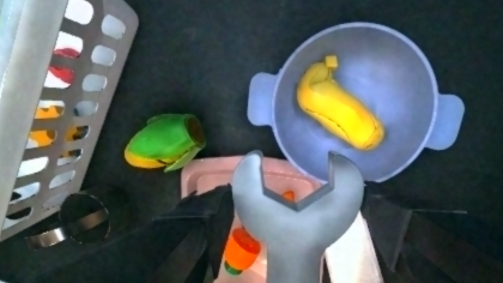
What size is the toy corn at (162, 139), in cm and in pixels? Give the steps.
Actual size ≈ 5.5 cm
Edge pixels: (129, 152), (187, 130)
Size in pixels = √((187 − 129)² + (152 − 130)²) = 62 px
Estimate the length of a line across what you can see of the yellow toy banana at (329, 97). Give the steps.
Actual size ≈ 8.4 cm
Edge pixels: (309, 68), (365, 149)
Size in pixels = √((365 − 309)² + (149 − 68)²) = 98 px
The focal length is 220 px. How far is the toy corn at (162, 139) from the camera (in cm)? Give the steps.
Distance from the camera = focal length × actual size / size in pixels = 220 × 5.5 / 62 = 19.5 cm
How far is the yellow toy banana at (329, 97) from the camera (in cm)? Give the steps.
Distance from the camera = focal length × actual size / size in pixels = 220 × 8.4 / 98 = 18.9 cm
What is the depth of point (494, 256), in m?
0.038
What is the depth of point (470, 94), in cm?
20.6
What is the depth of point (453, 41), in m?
0.200
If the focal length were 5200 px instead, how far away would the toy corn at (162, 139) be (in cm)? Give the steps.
Distance from the camera = focal length × actual size / size in pixels = 5200 × 5.5 / 62 = 461.3 cm
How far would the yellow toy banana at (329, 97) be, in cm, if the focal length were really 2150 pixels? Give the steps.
Distance from the camera = focal length × actual size / size in pixels = 2150 × 8.4 / 98 = 184.3 cm
